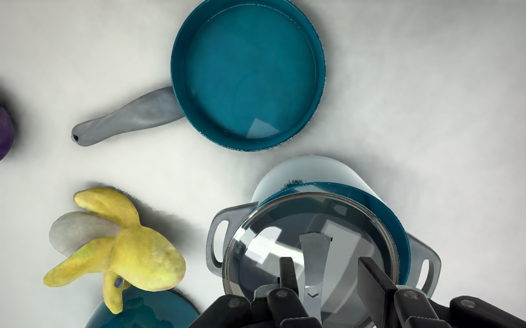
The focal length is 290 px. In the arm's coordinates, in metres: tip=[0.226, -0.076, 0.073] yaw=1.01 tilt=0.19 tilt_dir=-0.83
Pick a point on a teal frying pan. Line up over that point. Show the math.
Teal frying pan: at (253, 65)
Spot straight below the gripper: (321, 260)
Error right in the image ≈ -0.048 m
Error up in the image ≈ 0.113 m
Image right, in the arm's axes = (cos(yaw), sin(yaw)) = (cos(1.01), sin(1.01)) = (0.532, 0.847)
Image up, in the arm's axes = (-sin(yaw), cos(yaw)) = (-0.847, 0.532)
Move = error right * image right + error up * image up = -0.048 * (0.532, 0.847) + 0.113 * (-0.847, 0.532) = (-0.121, 0.019) m
Target = tip + move = (0.226, -0.076) + (-0.121, 0.019) = (0.105, -0.057) m
Length of the move = sqrt((-0.121)^2 + 0.019^2) = 0.122 m
Lined up before the move (within 0.02 m)? 0.122 >= 0.02, so no
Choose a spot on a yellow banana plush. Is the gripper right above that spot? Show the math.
Yellow banana plush: at (116, 230)
Spot straight below the gripper: (321, 260)
Error right in the image ≈ -0.163 m
Error up in the image ≈ -0.019 m (measured in the arm's xy plane; from this camera angle, the point appears above the landing spot)
Image right, in the arm's axes = (cos(yaw), sin(yaw)) = (cos(1.01), sin(1.01)) = (0.532, 0.847)
Image up, in the arm's axes = (-sin(yaw), cos(yaw)) = (-0.847, 0.532)
Move = error right * image right + error up * image up = -0.163 * (0.532, 0.847) + (-0.019) * (-0.847, 0.532) = (-0.071, -0.148) m
Target = tip + move = (0.226, -0.076) + (-0.071, -0.148) = (0.155, -0.224) m
Length of the move = sqrt((-0.071)^2 + (-0.148)^2) = 0.164 m
Lined up (within 0.02 m)? 0.164 >= 0.02, so no
